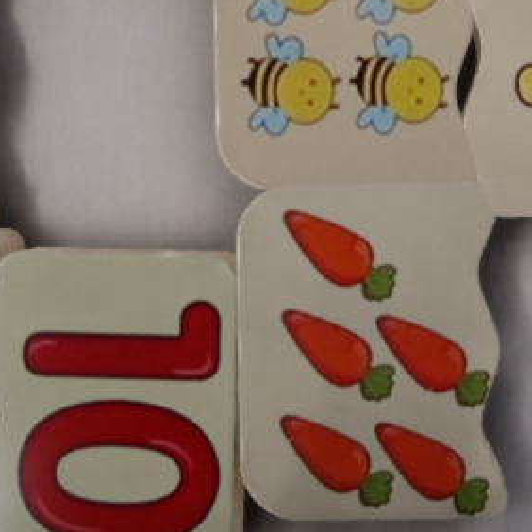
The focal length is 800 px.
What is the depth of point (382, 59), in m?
0.085
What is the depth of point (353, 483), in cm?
8.4
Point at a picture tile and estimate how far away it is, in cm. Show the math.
Location: (376, 48)
Endpoints: (213, 25), (473, 20)
Apparent size = √((473 - 213)² + (25 - 20)²) = 260 px
Actual size ≈ 2.8 cm
Depth = focal length × actual size / apparent size = 800 × 2.8 / 260 = 8.6 cm
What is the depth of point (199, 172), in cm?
9.2
